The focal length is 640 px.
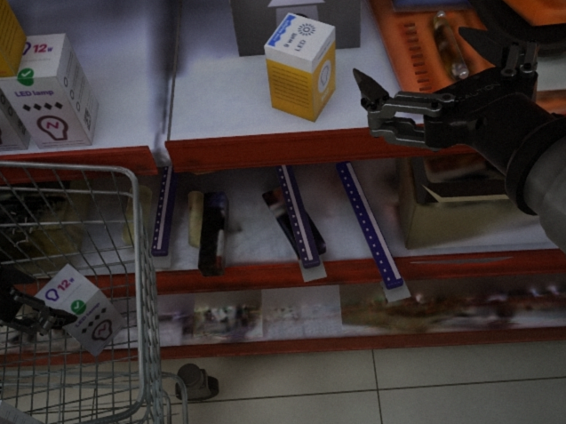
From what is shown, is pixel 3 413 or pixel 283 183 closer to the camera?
pixel 3 413

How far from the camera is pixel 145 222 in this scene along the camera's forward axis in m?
1.07

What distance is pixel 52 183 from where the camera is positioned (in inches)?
42.07

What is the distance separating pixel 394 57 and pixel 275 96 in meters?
0.16

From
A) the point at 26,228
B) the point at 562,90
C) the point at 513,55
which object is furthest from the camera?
the point at 26,228

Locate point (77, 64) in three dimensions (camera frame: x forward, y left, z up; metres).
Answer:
(0.741, 0.236, 0.170)

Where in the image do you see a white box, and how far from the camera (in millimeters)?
(56,96), 701 millimeters

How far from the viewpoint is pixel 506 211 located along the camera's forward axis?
37.09 inches

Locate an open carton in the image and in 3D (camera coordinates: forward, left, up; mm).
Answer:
(442,227), at (975, -241, -23)

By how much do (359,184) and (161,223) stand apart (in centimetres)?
33.8

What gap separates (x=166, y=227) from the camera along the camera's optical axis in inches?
42.16

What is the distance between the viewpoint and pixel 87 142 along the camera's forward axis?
76.9cm

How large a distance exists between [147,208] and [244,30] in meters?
0.40

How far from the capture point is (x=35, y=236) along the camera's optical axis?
1.01 meters

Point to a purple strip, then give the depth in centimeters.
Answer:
(400, 288), 97.9 centimeters

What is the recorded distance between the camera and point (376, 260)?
1.00 meters

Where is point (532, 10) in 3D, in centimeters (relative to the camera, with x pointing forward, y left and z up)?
(73.5, -28.5, 23.0)

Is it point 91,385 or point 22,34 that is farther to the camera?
point 91,385

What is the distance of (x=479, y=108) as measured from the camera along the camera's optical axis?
17.77 inches

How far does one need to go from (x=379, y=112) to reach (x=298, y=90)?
0.28 metres
